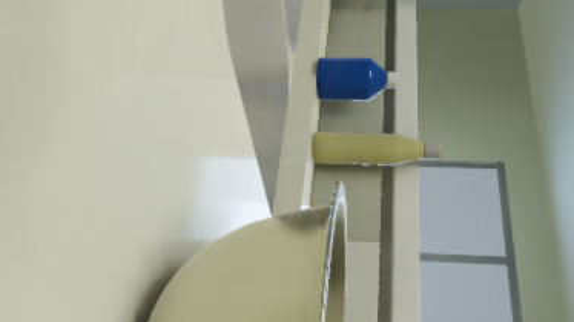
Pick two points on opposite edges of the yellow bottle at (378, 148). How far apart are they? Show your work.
Real span ≈ 20.0 cm
Edges: (311, 147), (441, 150)
Span in pixels = √((441 − 311)² + (150 − 147)²) = 130 px
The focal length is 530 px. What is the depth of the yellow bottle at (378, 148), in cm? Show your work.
Depth = focal length × real span ÷ span in pixels = 530 × 20.0 ÷ 130 = 81.5 cm
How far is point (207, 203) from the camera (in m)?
0.30
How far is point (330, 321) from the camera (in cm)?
33.5
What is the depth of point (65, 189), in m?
0.16
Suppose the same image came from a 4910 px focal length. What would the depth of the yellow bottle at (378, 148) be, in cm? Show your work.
Depth = focal length × real span ÷ span in pixels = 4910 × 20.0 ÷ 130 = 755.4 cm
